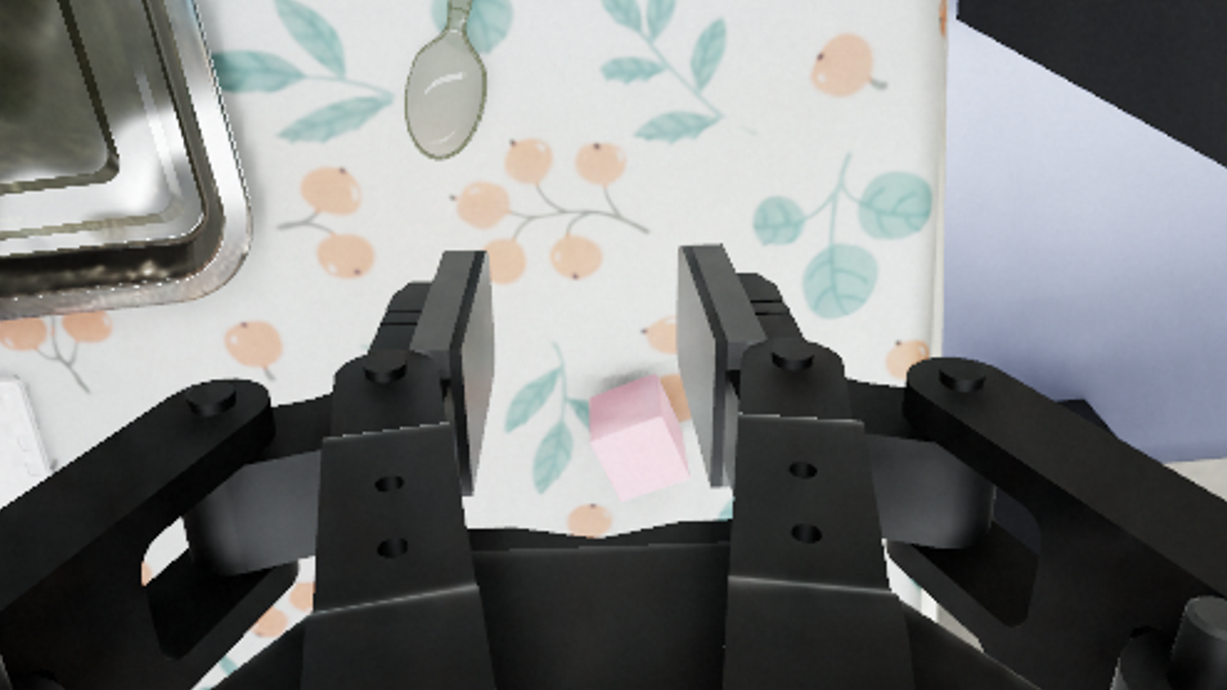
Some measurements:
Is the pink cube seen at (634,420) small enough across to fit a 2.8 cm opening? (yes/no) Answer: no
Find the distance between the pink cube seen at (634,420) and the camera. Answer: 42.0 cm
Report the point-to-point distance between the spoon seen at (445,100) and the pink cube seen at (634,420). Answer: 15.3 cm
